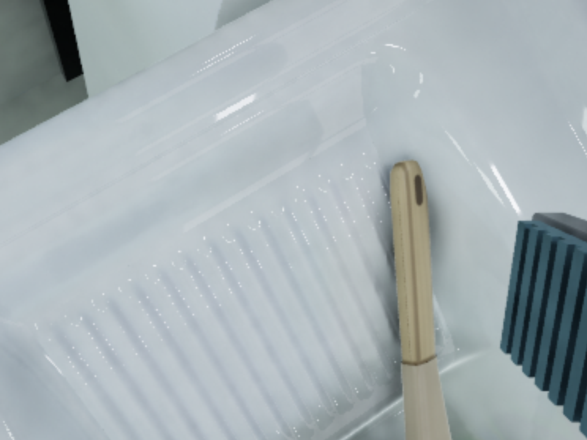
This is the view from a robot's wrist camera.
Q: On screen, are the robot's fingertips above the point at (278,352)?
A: yes
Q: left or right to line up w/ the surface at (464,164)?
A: right
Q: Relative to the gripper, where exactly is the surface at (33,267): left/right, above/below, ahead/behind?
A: left 11.9 centimeters, down 6.1 centimeters and forward 20.8 centimeters
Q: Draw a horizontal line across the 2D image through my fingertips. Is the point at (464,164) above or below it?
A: above
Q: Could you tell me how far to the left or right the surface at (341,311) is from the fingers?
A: right 6.5 centimeters
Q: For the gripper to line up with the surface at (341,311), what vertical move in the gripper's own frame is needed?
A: down 11.5 centimeters
